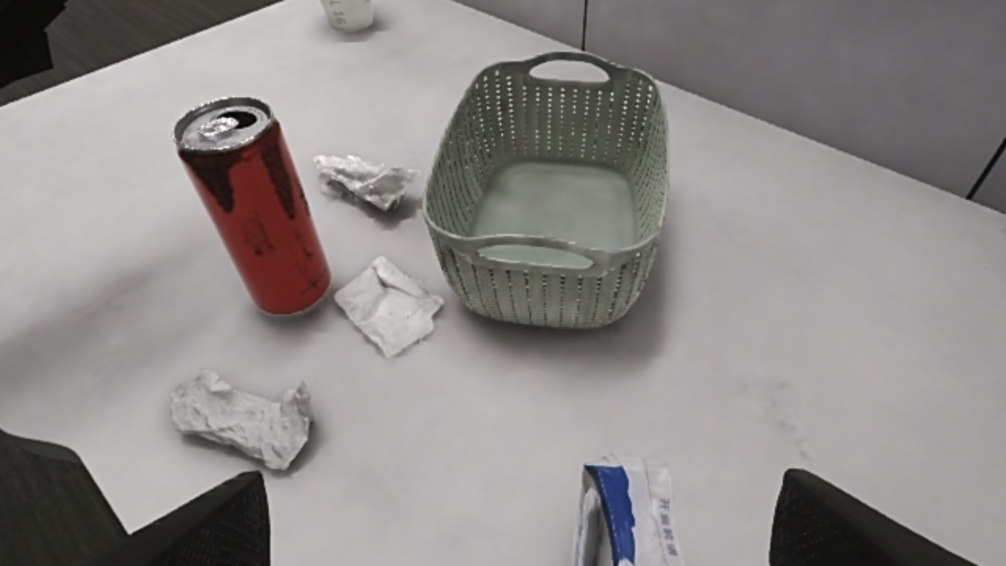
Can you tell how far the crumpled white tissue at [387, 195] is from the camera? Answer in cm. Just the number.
49.6

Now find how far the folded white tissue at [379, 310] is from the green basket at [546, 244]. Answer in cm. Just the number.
14.8

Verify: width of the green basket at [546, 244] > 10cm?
yes

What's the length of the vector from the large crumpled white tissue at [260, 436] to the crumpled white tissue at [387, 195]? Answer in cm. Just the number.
20.6

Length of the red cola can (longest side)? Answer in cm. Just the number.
15.1

